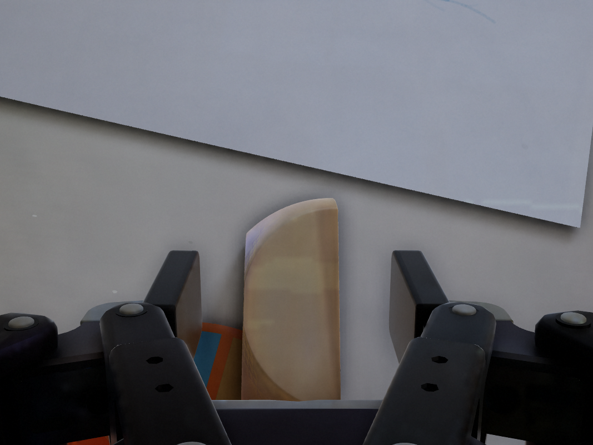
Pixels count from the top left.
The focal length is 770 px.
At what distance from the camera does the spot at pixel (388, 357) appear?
21.2cm
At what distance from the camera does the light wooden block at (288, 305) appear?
19.0cm
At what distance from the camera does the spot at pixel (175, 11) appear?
24.3cm
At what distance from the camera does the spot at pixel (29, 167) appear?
22.8cm
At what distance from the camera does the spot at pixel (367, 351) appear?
21.2cm
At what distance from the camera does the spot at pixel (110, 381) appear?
12.1cm
